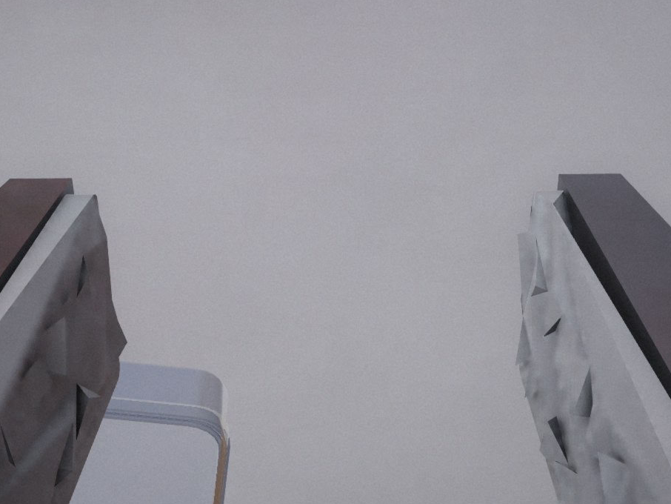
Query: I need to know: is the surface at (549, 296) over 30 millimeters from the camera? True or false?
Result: true
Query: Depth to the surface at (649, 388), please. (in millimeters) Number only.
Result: 44
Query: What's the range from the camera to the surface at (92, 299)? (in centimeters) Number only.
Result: 6.5
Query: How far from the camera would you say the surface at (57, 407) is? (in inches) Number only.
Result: 2.3
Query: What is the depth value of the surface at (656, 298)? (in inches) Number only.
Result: 2.0
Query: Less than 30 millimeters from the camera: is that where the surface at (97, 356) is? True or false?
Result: false
